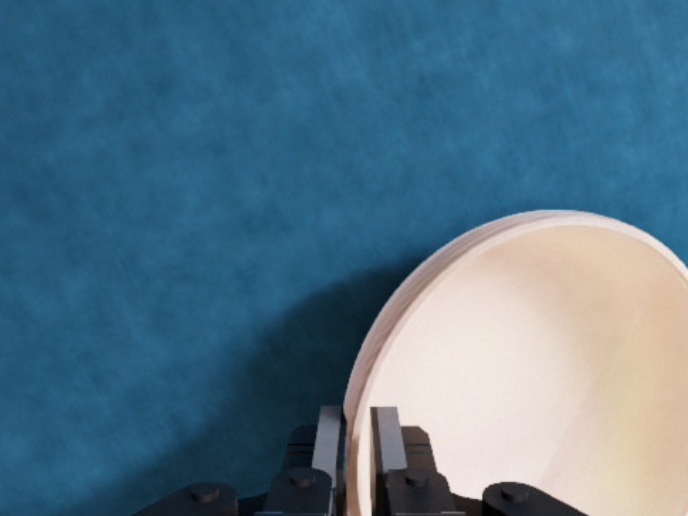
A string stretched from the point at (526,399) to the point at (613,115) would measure 94 mm.
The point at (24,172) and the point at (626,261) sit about 168 mm from each other.
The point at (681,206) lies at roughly 275 mm from the camera.
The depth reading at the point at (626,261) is 239 mm.
